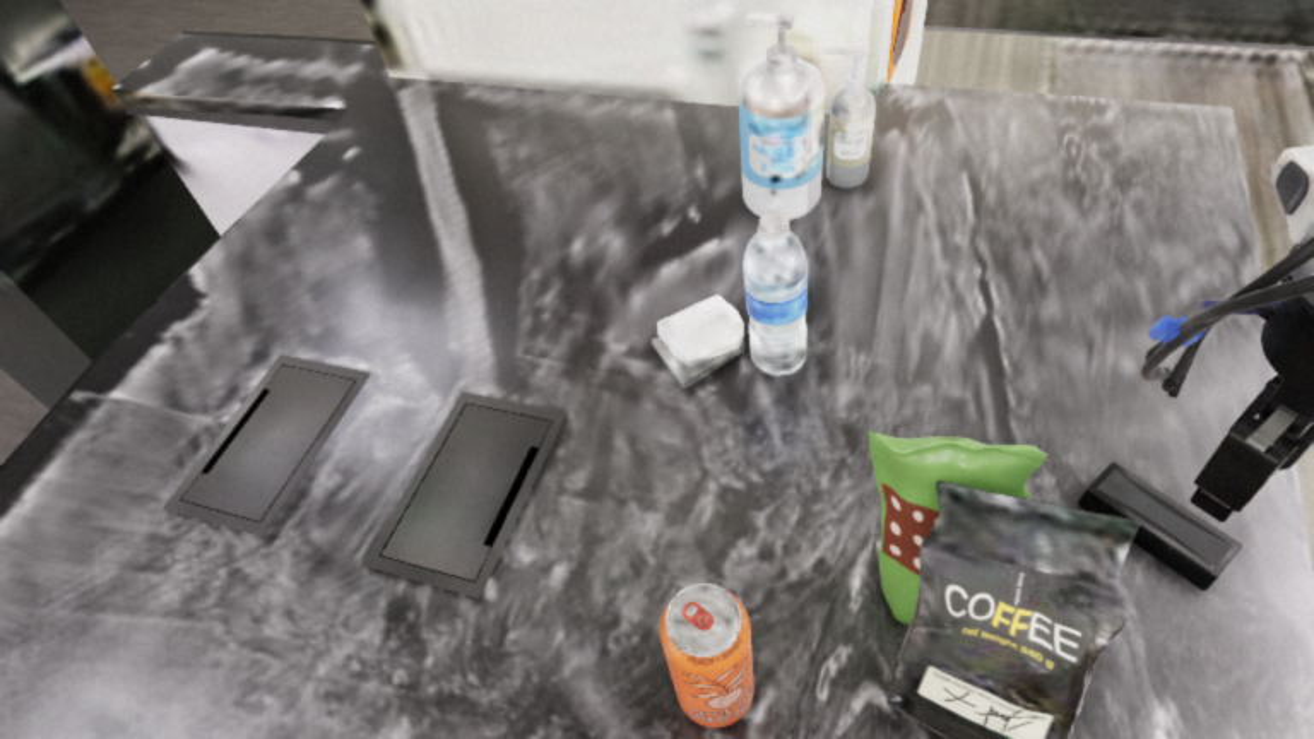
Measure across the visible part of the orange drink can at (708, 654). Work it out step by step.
True size ≈ 6.2 cm
Edge pixels: (665, 657), (750, 652)
Size in pixels = sqrt((750 - 665)^2 + (657 - 652)^2) = 85 px
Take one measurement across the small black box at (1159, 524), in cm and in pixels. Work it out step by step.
True size ≈ 5.3 cm
Edge pixels: (1143, 550), (1175, 501)
Size in pixels = sqrt((1175 - 1143)^2 + (550 - 501)^2) = 59 px
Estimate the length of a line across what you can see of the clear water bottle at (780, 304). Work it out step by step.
True size ≈ 6.2 cm
Edge pixels: (745, 304), (807, 304)
Size in pixels = 807 - 745 = 62 px
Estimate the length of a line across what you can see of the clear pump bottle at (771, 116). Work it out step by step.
True size ≈ 10.1 cm
Edge pixels: (739, 116), (824, 116)
Size in pixels = 824 - 739 = 85 px
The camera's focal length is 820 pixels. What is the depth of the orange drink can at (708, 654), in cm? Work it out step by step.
Depth = focal length * true size / size in pixels = 820 * 6.2 / 85 = 59.8 cm
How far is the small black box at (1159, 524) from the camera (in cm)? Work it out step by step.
Depth = focal length * true size / size in pixels = 820 * 5.3 / 59 = 73.7 cm
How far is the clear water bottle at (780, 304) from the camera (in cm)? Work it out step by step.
Depth = focal length * true size / size in pixels = 820 * 6.2 / 62 = 82.0 cm
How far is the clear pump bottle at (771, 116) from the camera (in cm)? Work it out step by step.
Depth = focal length * true size / size in pixels = 820 * 10.1 / 85 = 97.4 cm
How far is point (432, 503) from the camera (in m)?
0.86
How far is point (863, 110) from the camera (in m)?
1.01
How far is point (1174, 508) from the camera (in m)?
0.73
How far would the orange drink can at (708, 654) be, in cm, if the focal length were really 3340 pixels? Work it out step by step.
Depth = focal length * true size / size in pixels = 3340 * 6.2 / 85 = 243.6 cm
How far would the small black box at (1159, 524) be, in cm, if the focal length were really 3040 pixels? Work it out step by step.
Depth = focal length * true size / size in pixels = 3040 * 5.3 / 59 = 273.1 cm
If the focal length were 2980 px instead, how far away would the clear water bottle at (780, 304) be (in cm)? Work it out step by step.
Depth = focal length * true size / size in pixels = 2980 * 6.2 / 62 = 298.0 cm
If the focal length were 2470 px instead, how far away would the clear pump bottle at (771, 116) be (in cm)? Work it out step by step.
Depth = focal length * true size / size in pixels = 2470 * 10.1 / 85 = 293.5 cm
